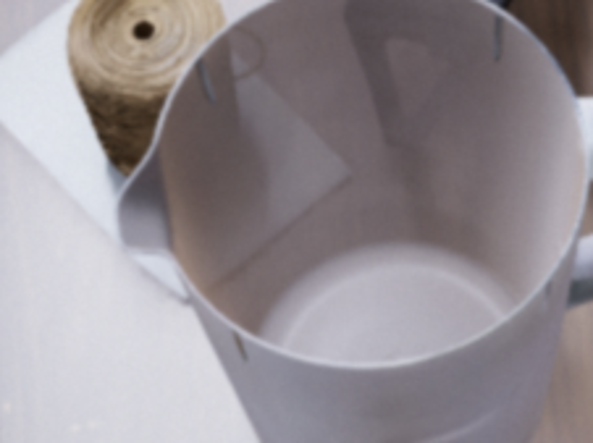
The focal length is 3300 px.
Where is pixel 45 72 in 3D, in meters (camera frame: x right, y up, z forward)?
(-0.117, 0.070, 1.549)

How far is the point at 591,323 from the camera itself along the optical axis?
4.881ft

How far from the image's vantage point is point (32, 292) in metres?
1.512

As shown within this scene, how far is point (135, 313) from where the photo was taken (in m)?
1.505

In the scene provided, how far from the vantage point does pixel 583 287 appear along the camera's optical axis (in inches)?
54.26

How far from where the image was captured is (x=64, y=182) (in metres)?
1.527

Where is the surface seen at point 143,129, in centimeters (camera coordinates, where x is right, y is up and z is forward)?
(-6.7, 4.0, 145.1)

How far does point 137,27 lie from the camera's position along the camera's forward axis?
1.435m

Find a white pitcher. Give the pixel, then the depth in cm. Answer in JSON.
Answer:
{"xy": [292, 187], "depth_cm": 141.5}

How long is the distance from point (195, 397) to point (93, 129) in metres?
0.140

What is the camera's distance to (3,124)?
1539 millimetres

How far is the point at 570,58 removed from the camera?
1.535 m
